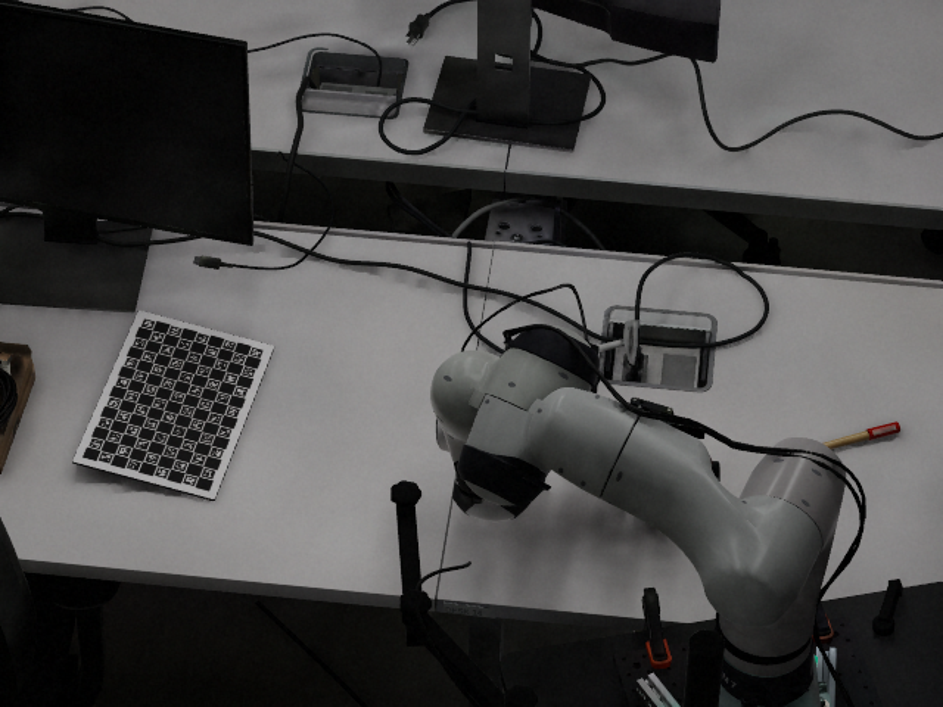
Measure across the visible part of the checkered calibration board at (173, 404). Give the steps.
Actual size ≈ 20.3 cm
Endpoints: (107, 379), (241, 431)
Apparent size = √((241 - 107)² + (431 - 379)²) = 144 px
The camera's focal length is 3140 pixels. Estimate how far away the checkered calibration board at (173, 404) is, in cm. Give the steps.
Distance = focal length · actual size / apparent size = 3140 · 20.3 / 144 = 442.7 cm
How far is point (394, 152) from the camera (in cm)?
474.5
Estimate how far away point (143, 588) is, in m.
5.09
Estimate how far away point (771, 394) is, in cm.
439.5
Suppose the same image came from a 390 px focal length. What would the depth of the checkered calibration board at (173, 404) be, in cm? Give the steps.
Distance = focal length · actual size / apparent size = 390 · 20.3 / 144 = 55.0 cm
